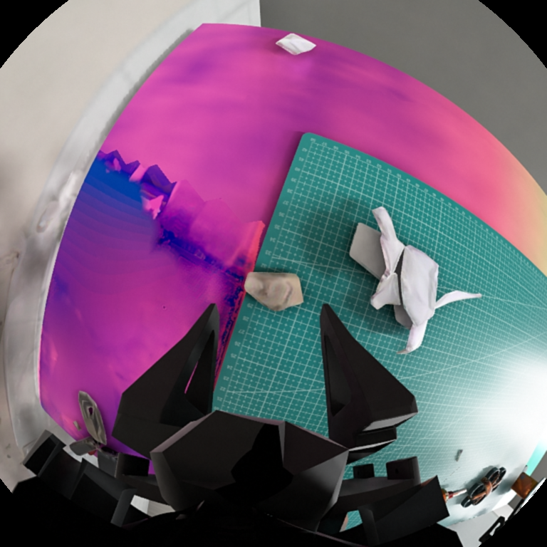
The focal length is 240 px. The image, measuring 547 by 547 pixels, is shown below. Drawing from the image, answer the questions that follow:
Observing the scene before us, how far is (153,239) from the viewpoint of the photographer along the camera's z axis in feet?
0.57

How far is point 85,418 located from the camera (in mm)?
163

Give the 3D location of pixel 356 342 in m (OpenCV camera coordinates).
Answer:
(0.036, 0.030, 0.096)

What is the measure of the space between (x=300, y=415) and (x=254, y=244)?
14.0 cm

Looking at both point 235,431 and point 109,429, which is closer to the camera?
point 235,431

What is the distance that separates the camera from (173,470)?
1.2 cm

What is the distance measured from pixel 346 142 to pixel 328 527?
232 millimetres

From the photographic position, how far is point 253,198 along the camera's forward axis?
0.17m

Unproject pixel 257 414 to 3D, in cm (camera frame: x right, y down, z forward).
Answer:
(-1.3, 11.2, 16.4)

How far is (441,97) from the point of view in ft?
0.59

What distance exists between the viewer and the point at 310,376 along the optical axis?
16.6 centimetres

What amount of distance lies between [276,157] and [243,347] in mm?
151

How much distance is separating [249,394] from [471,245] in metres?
0.24

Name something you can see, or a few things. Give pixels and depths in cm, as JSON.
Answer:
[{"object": "crumpled white tissue", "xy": [389, 258], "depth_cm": 13.3}, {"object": "beige scrap", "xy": [271, 285], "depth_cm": 15.8}, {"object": "black car keys", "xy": [93, 429], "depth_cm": 16.2}, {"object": "folded white paper", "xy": [295, 45], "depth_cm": 16.6}]

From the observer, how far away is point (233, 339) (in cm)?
16.5

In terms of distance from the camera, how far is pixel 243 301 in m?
0.17

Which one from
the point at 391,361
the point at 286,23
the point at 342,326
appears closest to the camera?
the point at 342,326

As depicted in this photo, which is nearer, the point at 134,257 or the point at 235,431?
the point at 235,431
